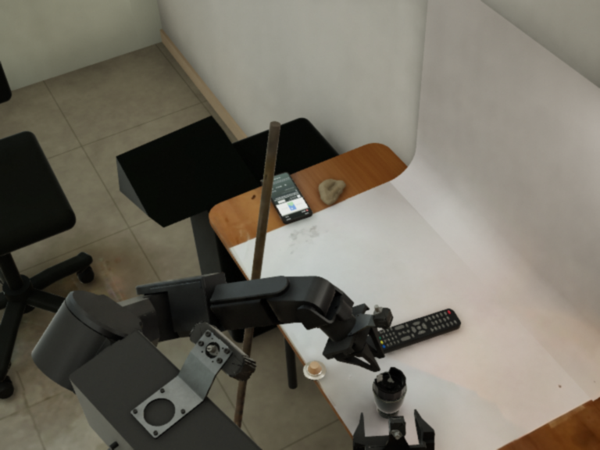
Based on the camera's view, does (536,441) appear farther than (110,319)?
Yes

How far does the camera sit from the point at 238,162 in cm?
214.1

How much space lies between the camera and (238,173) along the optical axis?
2120 mm

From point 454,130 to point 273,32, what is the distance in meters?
0.923

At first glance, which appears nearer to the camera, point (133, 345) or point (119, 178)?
point (133, 345)

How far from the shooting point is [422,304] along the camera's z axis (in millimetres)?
1739

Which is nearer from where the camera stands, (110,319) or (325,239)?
(110,319)

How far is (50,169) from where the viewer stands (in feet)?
7.885

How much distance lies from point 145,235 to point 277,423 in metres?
0.895

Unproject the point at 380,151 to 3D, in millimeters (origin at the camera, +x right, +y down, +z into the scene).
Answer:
(203, -185, 2080)

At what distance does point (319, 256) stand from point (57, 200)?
85.6cm

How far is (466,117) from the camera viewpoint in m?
1.721

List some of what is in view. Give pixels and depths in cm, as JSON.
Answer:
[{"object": "black remote control", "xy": [426, 324], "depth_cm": 168.1}, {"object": "long thin pole", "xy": [275, 128], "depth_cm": 152.0}, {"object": "black phone", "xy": [288, 208], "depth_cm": 193.9}, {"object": "copper-gold truncated cone", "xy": [316, 371], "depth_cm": 161.8}, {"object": "glass container", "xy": [390, 398], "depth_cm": 149.0}]

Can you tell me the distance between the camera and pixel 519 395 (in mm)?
1578

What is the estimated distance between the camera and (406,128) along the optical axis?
1983mm

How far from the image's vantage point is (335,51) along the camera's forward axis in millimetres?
2176

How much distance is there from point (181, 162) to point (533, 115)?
96.0cm

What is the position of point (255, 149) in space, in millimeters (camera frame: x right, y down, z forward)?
(-123, -211, 2316)
